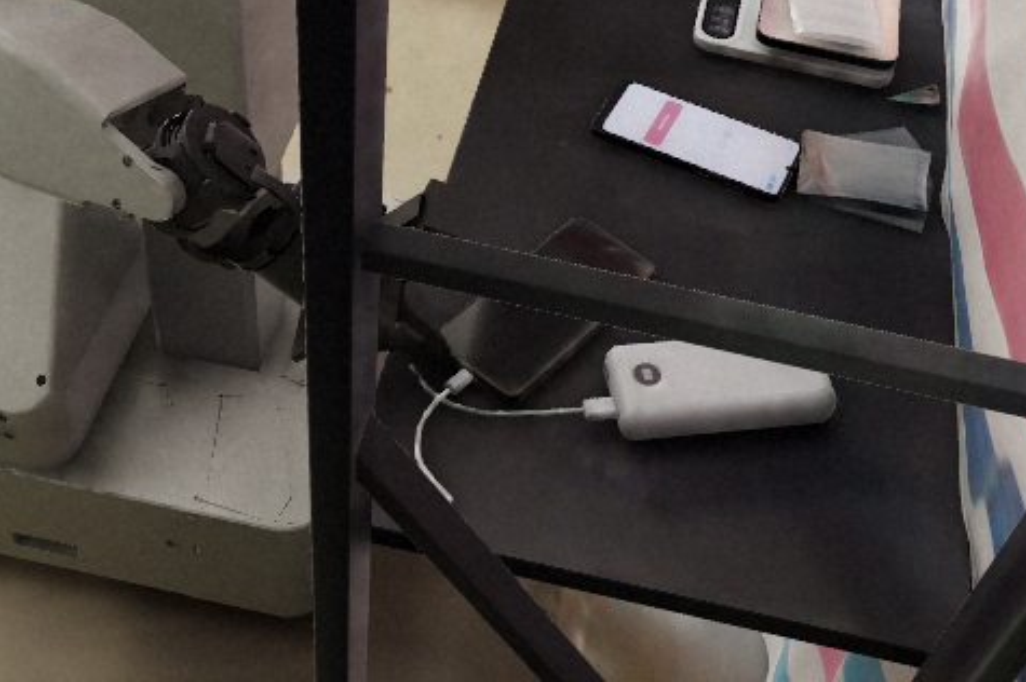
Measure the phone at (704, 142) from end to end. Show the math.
Actual size ≈ 16.5 cm
Edges: (602, 104), (790, 174)
Apparent size = √((790 − 602)² + (174 − 104)²) = 201 px
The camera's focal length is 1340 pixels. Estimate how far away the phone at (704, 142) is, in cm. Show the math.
Depth = focal length × actual size / apparent size = 1340 × 16.5 / 201 = 110.0 cm
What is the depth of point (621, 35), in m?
1.20
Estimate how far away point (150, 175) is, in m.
0.77
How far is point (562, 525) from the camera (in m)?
0.85
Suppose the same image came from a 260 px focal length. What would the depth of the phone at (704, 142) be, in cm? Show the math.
Depth = focal length × actual size / apparent size = 260 × 16.5 / 201 = 21.3 cm
